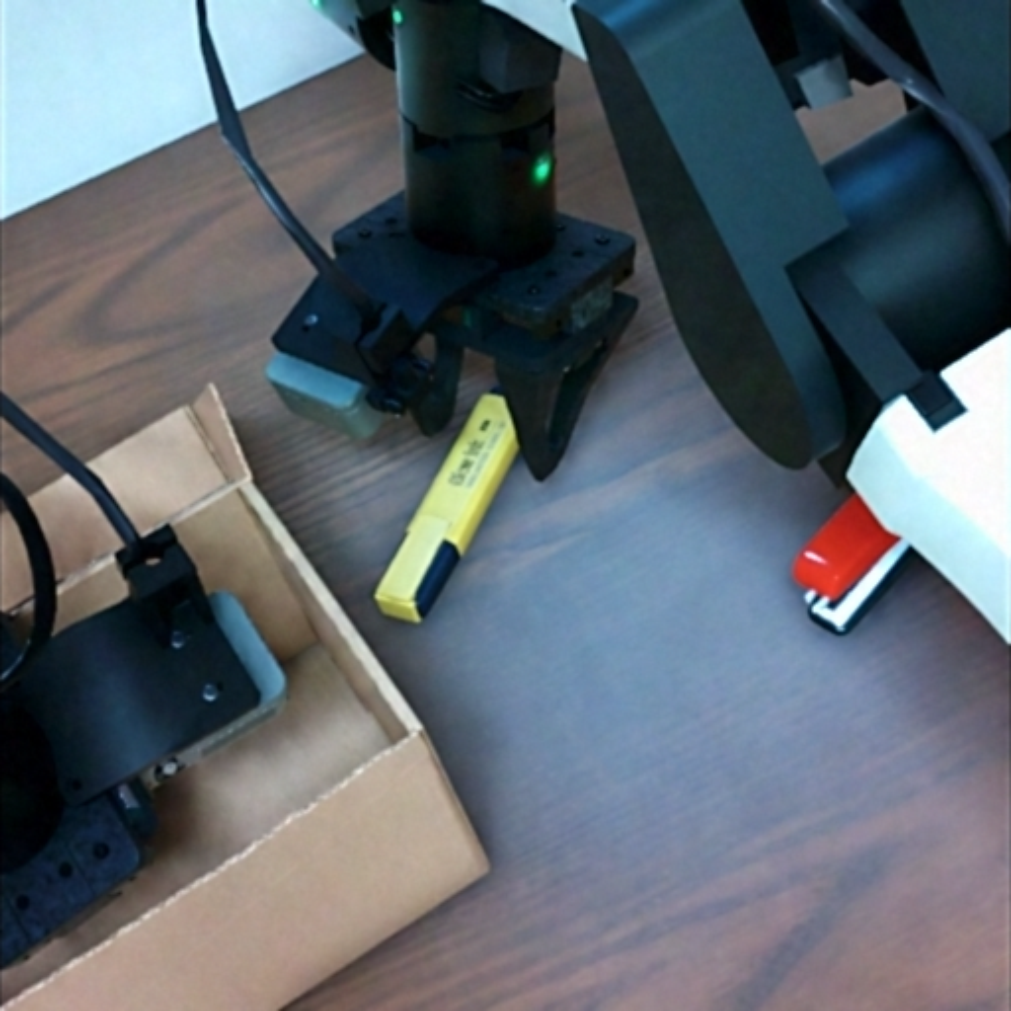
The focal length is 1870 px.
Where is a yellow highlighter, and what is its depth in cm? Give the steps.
Position in the image: (470, 498)
Opposite edges: (449, 456), (499, 482)
Size in pixels = √((499 − 449)² + (482 − 456)²) = 56 px
Real size ≈ 2.3 cm
Distance = focal length × real size ÷ size in pixels = 1870 × 2.3 ÷ 56 = 76.8 cm
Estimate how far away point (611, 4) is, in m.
0.419
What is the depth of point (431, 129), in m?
0.663
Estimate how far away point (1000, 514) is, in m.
0.424
